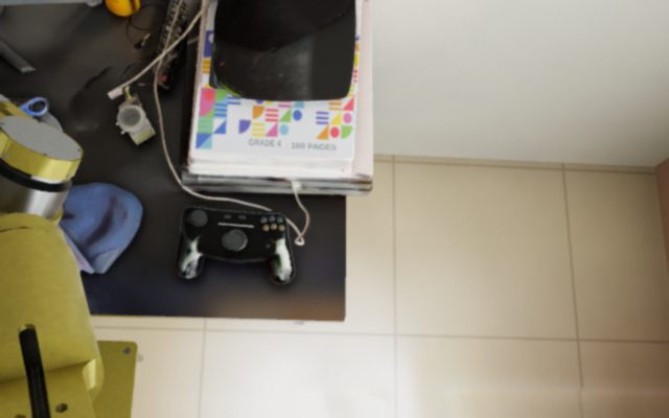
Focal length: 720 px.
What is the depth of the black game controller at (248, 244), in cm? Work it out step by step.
True size ≈ 15.2 cm
Opposite edges: (178, 240), (291, 247)
Size in pixels = √((291 - 178)² + (247 - 240)²) = 113 px
Distance = focal length · true size / size in pixels = 720 · 15.2 / 113 = 96.8 cm
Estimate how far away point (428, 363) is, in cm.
173.4
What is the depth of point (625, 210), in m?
1.900
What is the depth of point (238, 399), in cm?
167.0
